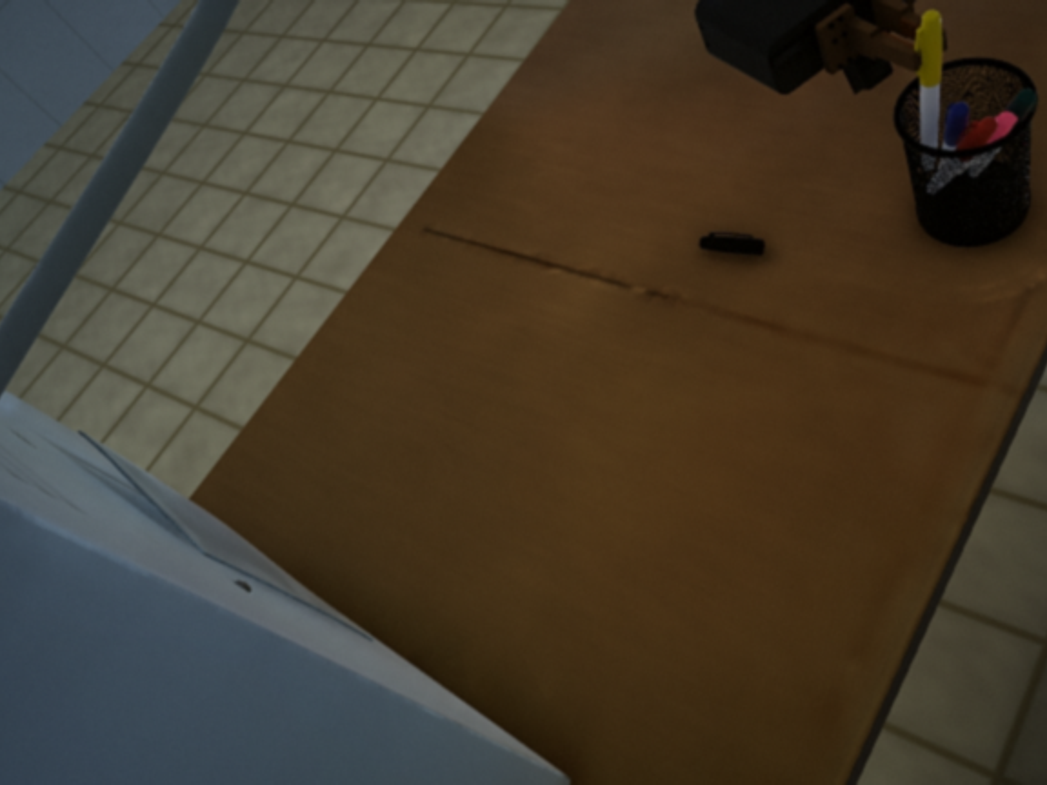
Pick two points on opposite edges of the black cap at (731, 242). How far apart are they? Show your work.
Actual size ≈ 5.3 cm
Edge pixels: (700, 240), (764, 245)
Apparent size = √((764 - 700)² + (245 - 240)²) = 64 px
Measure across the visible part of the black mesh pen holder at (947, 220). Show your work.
Actual size ≈ 8.4 cm
Edge pixels: (907, 159), (1030, 168)
Apparent size = √((1030 - 907)² + (168 - 159)²) = 123 px
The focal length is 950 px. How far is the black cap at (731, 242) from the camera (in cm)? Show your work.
Depth = focal length × actual size / apparent size = 950 × 5.3 / 64 = 78.7 cm
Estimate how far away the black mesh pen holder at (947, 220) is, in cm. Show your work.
Depth = focal length × actual size / apparent size = 950 × 8.4 / 123 = 64.9 cm
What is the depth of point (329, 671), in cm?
36.7
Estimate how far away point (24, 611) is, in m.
0.263
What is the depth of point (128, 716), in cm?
30.1
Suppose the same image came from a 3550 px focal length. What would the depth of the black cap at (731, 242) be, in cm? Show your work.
Depth = focal length × actual size / apparent size = 3550 × 5.3 / 64 = 294.0 cm
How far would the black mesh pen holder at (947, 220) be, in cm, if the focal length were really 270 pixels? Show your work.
Depth = focal length × actual size / apparent size = 270 × 8.4 / 123 = 18.4 cm
